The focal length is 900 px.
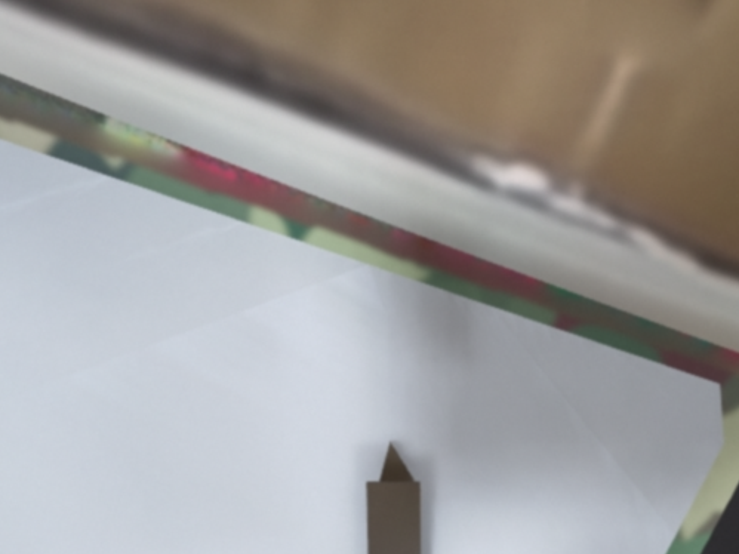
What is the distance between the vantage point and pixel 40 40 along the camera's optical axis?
0.615ft

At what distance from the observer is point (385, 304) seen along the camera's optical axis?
199 millimetres

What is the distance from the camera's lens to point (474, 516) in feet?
0.685

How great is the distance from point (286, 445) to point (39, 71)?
91 millimetres

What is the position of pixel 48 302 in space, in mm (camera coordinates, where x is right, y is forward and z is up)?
(-69, 204, -6)

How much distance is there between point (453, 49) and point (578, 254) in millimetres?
48

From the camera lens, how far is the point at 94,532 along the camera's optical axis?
0.708 feet

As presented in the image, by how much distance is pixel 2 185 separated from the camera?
0.654 feet

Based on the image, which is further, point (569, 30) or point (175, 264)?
point (175, 264)

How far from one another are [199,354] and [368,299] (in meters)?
0.040

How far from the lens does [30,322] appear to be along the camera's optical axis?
0.674 ft

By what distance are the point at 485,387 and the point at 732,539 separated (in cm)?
55.6

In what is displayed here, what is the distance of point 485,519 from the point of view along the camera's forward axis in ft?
0.685

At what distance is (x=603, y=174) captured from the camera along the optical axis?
0.185 metres

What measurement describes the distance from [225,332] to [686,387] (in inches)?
4.11

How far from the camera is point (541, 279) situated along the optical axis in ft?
0.625

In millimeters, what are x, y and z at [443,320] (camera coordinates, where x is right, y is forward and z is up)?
(17, 199, -10)

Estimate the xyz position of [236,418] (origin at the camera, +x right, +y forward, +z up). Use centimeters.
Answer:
(-3.0, 20.7, -3.2)

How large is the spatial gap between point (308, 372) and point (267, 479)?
0.028 meters
